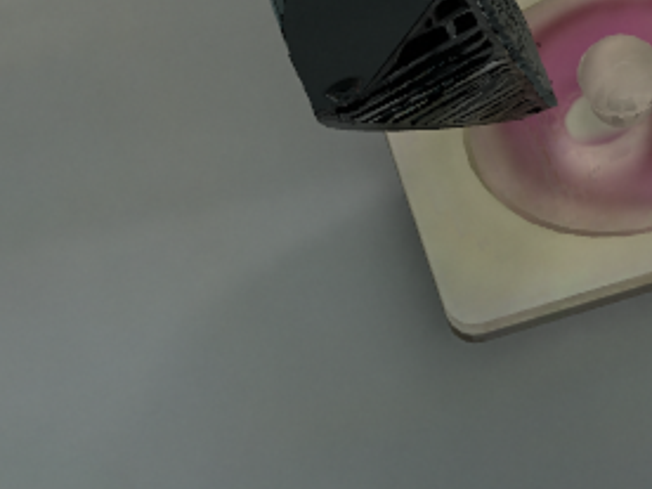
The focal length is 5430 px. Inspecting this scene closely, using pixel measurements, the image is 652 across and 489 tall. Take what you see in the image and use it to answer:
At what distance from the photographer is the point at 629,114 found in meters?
0.73

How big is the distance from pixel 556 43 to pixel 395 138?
0.085 feet

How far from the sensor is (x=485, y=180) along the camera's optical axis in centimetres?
73.7

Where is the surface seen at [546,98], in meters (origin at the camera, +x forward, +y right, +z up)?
(0.718, 0.029, 0.019)

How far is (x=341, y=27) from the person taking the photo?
2.176 feet

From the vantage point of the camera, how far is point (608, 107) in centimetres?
73.0

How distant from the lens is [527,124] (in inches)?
29.06

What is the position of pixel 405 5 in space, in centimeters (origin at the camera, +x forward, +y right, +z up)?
(66.4, 1.0, 2.9)

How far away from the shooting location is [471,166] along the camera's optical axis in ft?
2.43

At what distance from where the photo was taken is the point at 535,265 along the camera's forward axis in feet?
2.39

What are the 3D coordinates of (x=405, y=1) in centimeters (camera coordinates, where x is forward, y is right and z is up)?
(66.2, 1.0, 3.0)

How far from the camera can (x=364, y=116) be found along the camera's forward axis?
2.269 feet

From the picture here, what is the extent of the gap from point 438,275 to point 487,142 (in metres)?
0.02

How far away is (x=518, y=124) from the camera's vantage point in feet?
2.42
